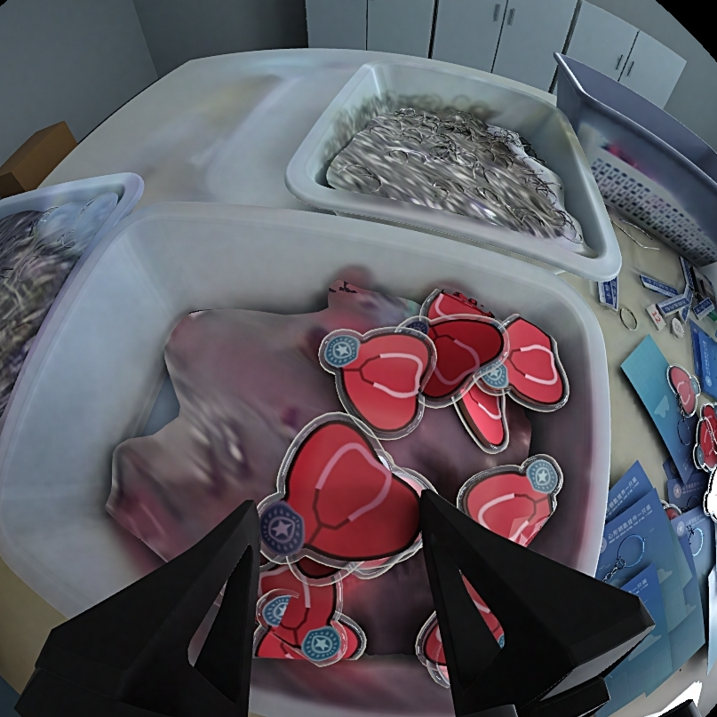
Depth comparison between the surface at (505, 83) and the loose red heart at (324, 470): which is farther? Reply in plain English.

Given the surface at (505, 83) and the loose red heart at (324, 470), the farther one from the lens is the surface at (505, 83).

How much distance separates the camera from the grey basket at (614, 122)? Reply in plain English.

The grey basket at (614, 122) appears at a camera distance of 24.2 cm.

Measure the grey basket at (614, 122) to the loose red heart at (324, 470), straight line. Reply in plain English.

The grey basket at (614, 122) and the loose red heart at (324, 470) sit about 43.7 cm from each other.

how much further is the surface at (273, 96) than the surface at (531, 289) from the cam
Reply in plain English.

The additional distance from the camera to the surface at (273, 96), beyond the surface at (531, 289), is 26.3 cm.

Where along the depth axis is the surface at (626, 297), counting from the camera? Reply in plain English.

The distance from the camera to the surface at (626, 297) is 29.1 cm.

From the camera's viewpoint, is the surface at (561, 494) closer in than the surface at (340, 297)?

yes

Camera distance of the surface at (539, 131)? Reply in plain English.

From the viewpoint of this photo, the surface at (539, 131) is 32.5 cm away.

